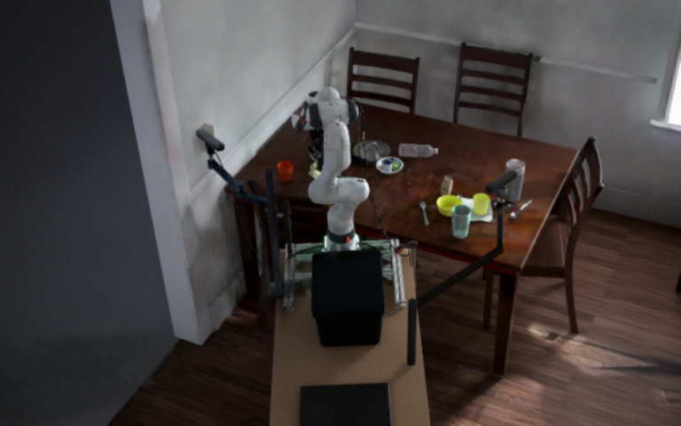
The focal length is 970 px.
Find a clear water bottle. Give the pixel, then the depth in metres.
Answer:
(422, 148), 4.951 metres

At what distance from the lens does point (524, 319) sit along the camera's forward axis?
5.11 meters

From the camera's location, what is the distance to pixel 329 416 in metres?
3.60

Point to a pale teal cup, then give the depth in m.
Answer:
[458, 217], 4.383 m

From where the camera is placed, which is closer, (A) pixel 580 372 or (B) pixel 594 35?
(A) pixel 580 372

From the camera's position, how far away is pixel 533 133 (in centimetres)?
575.2

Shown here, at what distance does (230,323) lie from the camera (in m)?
5.17

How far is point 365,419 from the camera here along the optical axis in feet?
11.74

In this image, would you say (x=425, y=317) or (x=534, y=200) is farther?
(x=425, y=317)

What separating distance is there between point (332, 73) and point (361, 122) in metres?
0.57

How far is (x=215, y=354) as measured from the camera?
16.368 ft

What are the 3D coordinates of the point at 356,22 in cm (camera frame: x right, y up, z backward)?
(9.3, 114.3, -584.3)

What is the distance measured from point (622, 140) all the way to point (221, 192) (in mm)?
2317

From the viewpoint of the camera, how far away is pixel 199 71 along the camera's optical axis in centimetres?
438.6

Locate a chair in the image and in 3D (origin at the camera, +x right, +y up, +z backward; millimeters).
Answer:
[414,68], at (413, 804, -5423)

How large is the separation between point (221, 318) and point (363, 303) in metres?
1.53

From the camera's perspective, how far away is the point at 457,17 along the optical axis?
552.8cm

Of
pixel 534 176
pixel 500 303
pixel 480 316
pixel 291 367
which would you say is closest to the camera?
pixel 291 367

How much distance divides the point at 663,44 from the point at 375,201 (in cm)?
177.1

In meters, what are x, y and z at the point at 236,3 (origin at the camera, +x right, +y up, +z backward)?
(-0.486, 0.974, -4.535)
